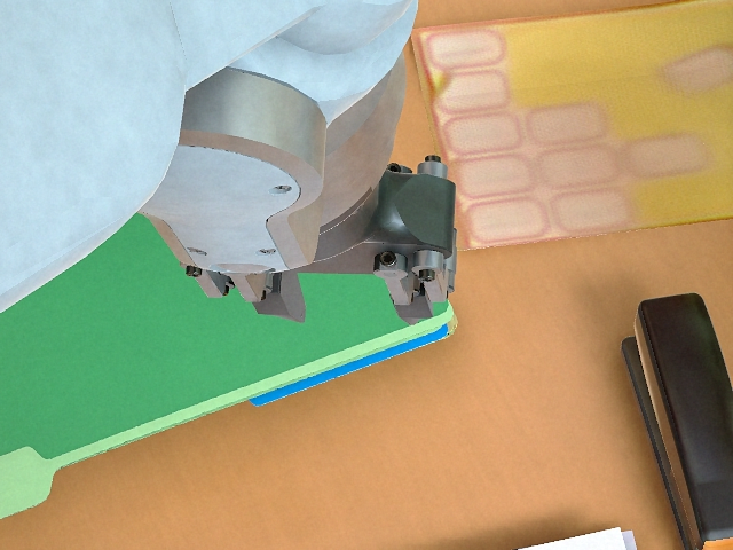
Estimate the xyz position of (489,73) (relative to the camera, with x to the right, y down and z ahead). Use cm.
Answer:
(6.6, -10.7, 96.5)

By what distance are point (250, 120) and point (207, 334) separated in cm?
46.9

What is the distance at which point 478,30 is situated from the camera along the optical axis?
979mm

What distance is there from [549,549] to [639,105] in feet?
0.913

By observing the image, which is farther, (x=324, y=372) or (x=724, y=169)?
(x=724, y=169)

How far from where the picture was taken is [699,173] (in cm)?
92.9

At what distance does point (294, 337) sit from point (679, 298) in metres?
0.177

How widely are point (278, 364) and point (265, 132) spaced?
45.4 centimetres

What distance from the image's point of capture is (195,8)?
1.136 ft

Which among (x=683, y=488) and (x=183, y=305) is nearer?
(x=683, y=488)

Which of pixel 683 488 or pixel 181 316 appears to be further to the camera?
pixel 181 316

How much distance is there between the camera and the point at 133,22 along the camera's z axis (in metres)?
0.328

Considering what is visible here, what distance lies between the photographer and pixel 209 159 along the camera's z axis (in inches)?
14.97

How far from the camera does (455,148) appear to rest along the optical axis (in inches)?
36.90

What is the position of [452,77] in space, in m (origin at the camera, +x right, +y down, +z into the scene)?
(0.046, -0.105, 0.963)

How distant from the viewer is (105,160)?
1.045 feet

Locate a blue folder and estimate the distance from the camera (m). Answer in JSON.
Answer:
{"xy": [347, 369], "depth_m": 0.826}

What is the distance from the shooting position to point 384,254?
58.3 cm
